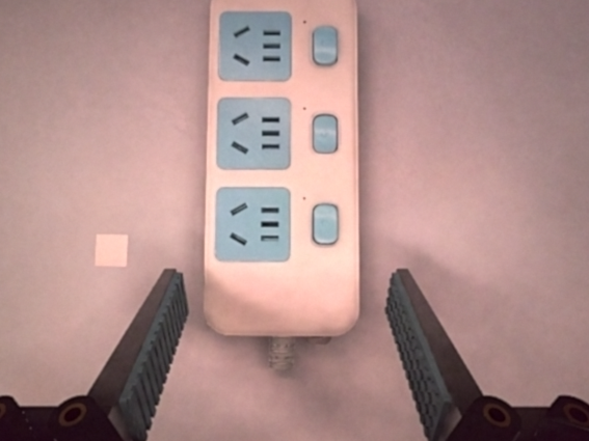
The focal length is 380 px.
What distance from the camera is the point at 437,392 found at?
0.356ft

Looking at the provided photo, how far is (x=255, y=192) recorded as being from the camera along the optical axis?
170mm

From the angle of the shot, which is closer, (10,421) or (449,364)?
(10,421)

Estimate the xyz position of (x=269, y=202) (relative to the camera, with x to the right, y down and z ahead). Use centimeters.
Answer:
(-1.1, -0.8, 17.0)

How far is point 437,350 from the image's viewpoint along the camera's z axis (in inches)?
4.66

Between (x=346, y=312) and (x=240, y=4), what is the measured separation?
0.151 m

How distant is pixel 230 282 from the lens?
167 mm

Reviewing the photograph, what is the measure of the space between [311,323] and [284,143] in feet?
0.268

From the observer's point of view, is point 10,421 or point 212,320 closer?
point 10,421

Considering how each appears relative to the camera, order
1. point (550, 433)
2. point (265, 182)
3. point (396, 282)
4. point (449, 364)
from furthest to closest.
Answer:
point (265, 182) → point (396, 282) → point (449, 364) → point (550, 433)

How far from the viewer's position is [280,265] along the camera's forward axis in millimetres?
168

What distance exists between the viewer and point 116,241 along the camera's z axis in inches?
6.60

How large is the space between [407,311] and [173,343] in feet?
0.290

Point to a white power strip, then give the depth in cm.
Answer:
(274, 30), 17.6 cm

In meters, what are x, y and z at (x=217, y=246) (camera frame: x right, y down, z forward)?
(-0.035, 0.012, 0.168)

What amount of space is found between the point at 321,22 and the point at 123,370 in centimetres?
16.6

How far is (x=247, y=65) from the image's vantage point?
175 mm

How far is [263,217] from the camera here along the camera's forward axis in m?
0.169
